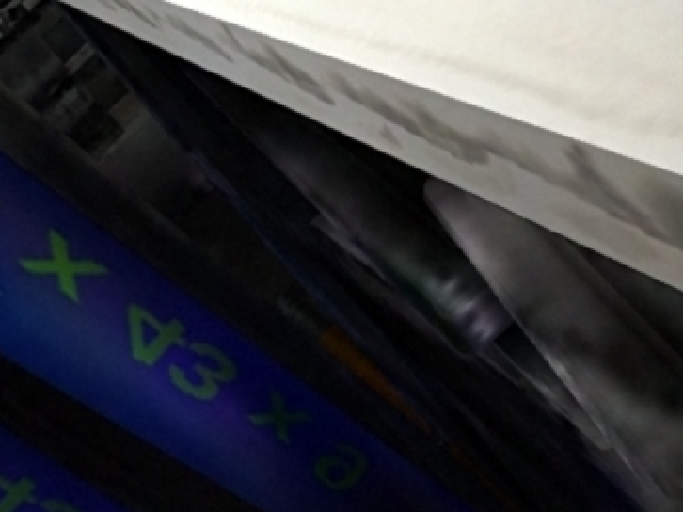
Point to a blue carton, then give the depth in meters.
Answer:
[253,401], 0.584 meters

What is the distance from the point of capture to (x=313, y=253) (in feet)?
2.62

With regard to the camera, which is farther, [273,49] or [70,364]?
[70,364]

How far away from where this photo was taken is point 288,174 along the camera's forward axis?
0.47m

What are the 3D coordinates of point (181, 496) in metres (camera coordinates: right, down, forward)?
(-0.118, 0.177, 0.694)

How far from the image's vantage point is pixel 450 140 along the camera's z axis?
16.5 cm

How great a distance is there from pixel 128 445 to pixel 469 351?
42.6cm

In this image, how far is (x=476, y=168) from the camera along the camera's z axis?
0.17 m

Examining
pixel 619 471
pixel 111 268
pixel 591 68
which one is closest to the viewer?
pixel 591 68

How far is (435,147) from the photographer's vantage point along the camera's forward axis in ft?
0.57

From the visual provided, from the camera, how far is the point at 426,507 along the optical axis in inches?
26.97

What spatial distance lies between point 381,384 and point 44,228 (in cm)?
94.0

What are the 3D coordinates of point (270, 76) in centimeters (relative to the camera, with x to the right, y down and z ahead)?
(-1.8, -4.5, 23.1)

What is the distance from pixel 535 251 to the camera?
0.32 meters

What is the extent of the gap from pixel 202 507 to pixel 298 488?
0.13m

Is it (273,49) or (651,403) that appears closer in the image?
(273,49)

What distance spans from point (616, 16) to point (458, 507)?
605 millimetres

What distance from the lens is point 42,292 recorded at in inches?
19.51
